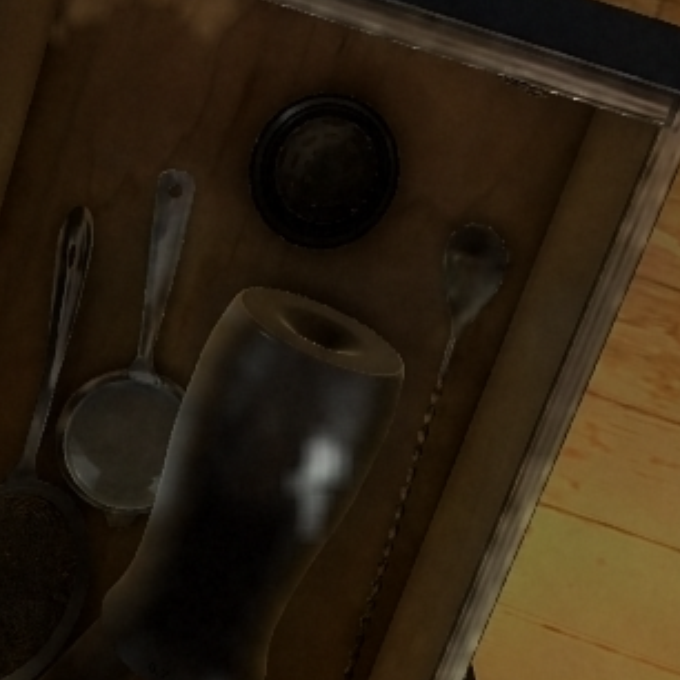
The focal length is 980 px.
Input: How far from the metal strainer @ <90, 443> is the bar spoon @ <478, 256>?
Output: 196 millimeters
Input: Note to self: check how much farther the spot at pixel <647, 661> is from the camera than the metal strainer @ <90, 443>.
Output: 769 millimeters
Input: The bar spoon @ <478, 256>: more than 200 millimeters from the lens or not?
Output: Yes
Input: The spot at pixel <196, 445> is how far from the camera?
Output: 403 millimeters
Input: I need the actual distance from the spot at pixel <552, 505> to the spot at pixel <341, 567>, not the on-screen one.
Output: 702 millimeters
